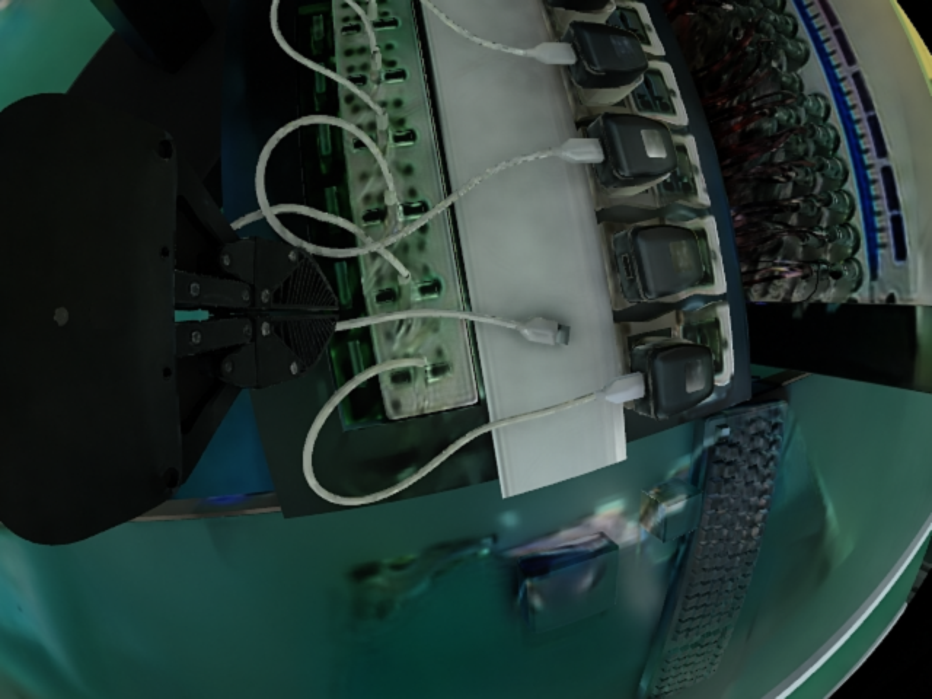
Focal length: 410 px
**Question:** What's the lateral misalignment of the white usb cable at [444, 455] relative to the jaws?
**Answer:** 2.3 in to the right or so.

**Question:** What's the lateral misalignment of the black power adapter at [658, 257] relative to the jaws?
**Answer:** 7.0 in to the right or so.

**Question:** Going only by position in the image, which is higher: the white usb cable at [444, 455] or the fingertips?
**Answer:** In the image, the fingertips appear higher than the white usb cable at [444, 455].

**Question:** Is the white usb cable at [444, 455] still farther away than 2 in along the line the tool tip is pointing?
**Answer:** no

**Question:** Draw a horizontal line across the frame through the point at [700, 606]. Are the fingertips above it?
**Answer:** Yes.

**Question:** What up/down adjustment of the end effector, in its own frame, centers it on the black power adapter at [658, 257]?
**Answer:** It's 1.5 in up in the gripper's frame.

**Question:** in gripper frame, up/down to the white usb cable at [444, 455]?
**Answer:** Estimate: 2.9 in down.

